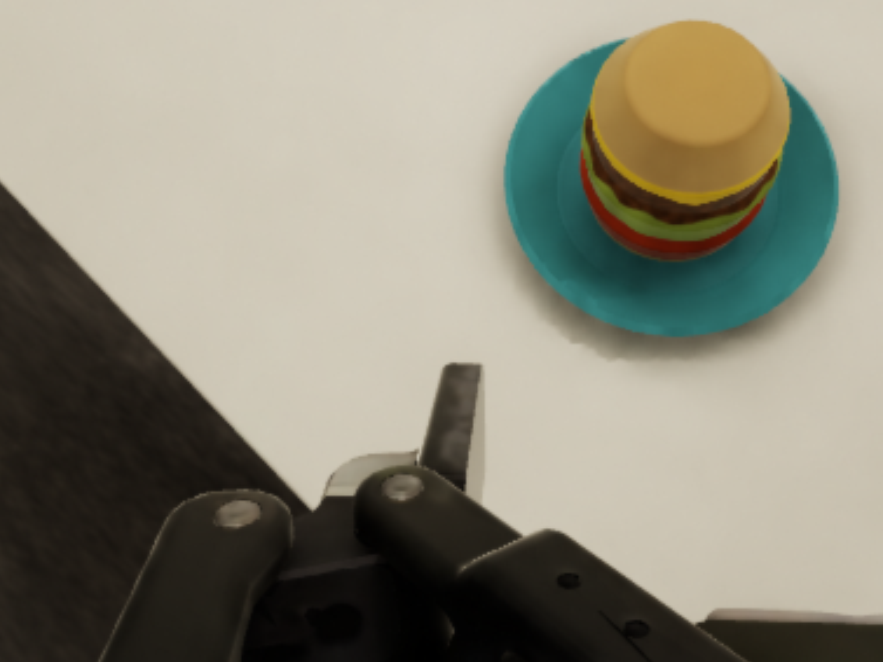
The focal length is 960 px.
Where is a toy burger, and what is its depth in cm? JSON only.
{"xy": [668, 169], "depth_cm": 22.8}
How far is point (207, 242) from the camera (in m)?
0.284
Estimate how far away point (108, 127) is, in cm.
29.8
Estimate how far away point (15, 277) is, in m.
1.143
